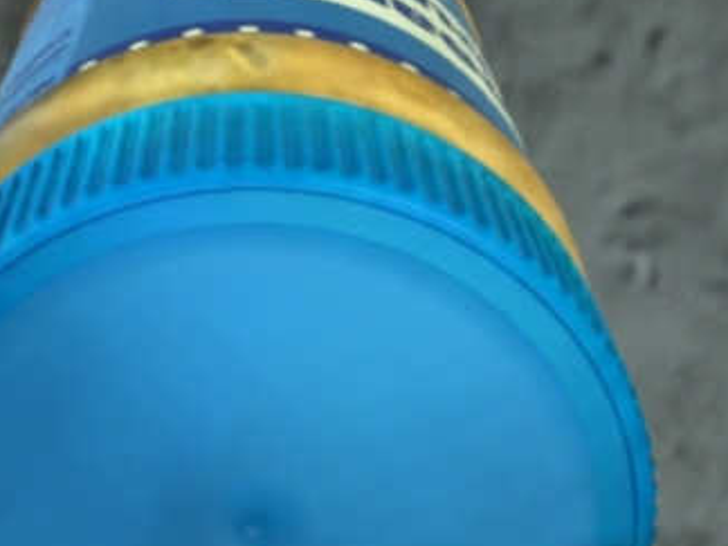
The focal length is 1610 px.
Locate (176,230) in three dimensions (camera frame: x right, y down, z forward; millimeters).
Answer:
(-15, -3, 130)

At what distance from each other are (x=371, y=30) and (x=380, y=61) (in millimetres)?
14

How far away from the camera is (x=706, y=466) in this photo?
297 millimetres

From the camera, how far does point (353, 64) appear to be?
156 millimetres

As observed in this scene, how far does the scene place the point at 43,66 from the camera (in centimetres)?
17.5

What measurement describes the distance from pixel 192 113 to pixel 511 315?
33 millimetres

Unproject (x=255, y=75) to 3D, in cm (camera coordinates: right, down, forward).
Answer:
(-1.0, -1.9, 15.3)

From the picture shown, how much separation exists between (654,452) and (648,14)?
8.1 cm

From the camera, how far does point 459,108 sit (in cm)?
15.9

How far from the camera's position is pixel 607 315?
283 millimetres

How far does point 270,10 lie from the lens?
0.552 feet

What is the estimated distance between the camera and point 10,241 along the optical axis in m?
0.130

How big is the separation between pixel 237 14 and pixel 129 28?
0.040ft

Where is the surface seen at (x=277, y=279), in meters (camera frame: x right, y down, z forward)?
(-0.007, 0.001, 0.133)

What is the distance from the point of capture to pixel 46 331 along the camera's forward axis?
0.134 m

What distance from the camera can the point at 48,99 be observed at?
15.6 cm

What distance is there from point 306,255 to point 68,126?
0.034 meters
